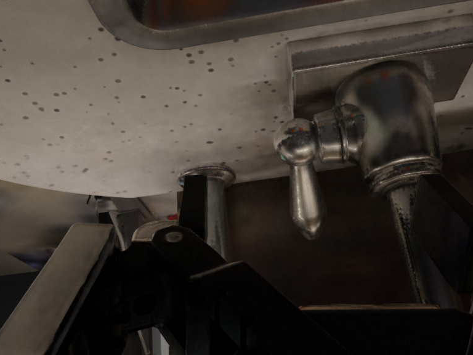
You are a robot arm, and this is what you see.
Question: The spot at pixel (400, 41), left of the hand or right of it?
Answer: The answer is right.

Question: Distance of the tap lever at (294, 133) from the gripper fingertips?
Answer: I estimate 7.4 cm.

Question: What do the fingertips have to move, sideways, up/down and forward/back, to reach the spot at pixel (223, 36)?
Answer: The fingertips need to go 2.8 cm left, 3.6 cm up and 8.8 cm forward.

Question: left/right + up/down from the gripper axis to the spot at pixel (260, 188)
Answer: To line the gripper up with the spot at pixel (260, 188) in its own frame, it should move 0.1 cm right and 10.0 cm down.

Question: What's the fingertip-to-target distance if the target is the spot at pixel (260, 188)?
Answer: Approximately 22.1 cm.

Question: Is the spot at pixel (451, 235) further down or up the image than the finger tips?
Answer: The spot at pixel (451, 235) is further down in the image.

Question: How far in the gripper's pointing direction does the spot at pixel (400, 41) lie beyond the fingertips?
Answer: 8.7 cm or so.

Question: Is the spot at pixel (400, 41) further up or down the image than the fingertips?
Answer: The spot at pixel (400, 41) is further up in the image.

